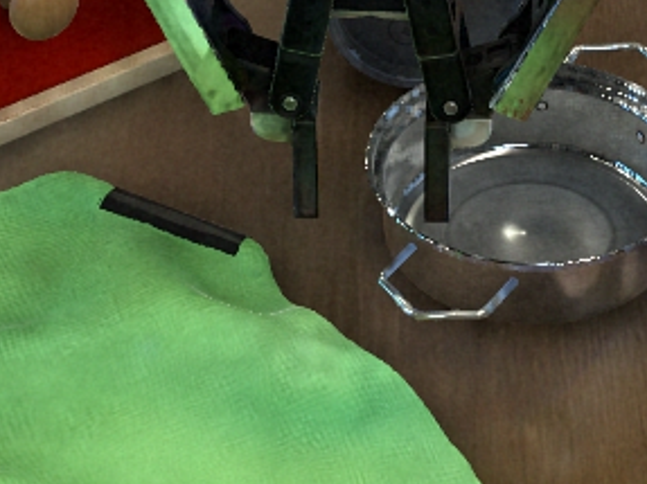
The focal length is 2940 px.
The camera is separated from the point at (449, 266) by 85 cm.
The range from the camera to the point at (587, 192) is 91 cm.
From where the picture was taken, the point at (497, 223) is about 90 cm away.
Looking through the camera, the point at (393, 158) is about 89 cm away.
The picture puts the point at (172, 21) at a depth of 83 cm.
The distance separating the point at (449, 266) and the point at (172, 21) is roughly 11 cm.
